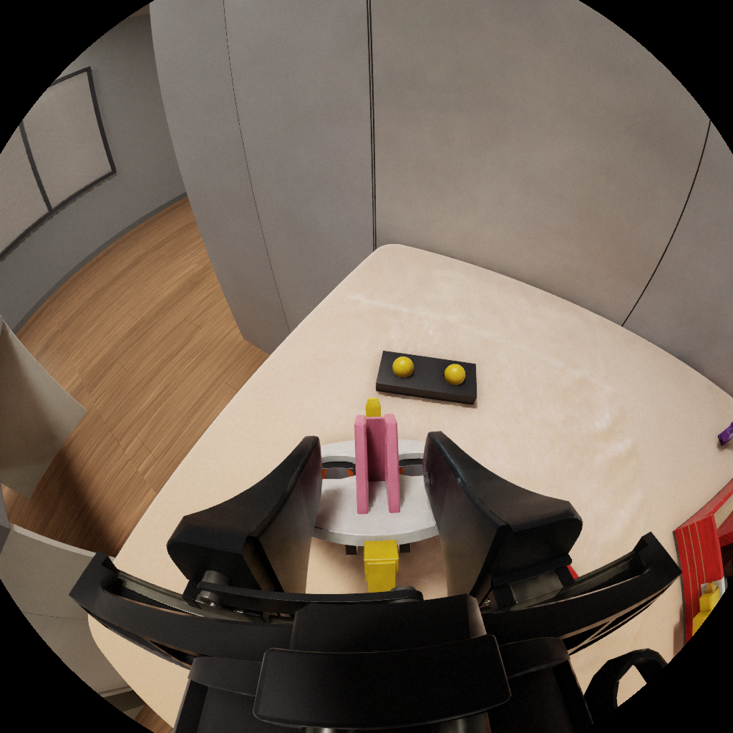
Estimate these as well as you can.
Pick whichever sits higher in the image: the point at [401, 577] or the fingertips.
The fingertips are higher in the image.
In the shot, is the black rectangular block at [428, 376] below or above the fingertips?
In the shot, the black rectangular block at [428, 376] is above the fingertips.
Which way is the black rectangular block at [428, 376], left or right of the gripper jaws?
Right for the black rectangular block.
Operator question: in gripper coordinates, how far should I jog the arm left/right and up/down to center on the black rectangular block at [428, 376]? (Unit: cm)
Move 4.9 centimetres right and 1.2 centimetres down.
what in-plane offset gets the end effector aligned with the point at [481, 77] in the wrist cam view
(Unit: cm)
Shift 12.3 centimetres right and 30.9 centimetres up.
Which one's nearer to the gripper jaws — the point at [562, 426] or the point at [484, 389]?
The point at [484, 389] is the nearer one.
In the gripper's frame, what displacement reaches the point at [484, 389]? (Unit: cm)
Go 10.2 centimetres right, 2.5 centimetres down and 12.3 centimetres forward.
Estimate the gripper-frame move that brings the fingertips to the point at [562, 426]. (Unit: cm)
In the gripper's own frame, the offset from the fingertips to the point at [562, 426] is 17.2 centimetres right, 4.7 centimetres down and 8.5 centimetres forward.
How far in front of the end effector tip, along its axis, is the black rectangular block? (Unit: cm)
Around 12.3 centimetres forward.
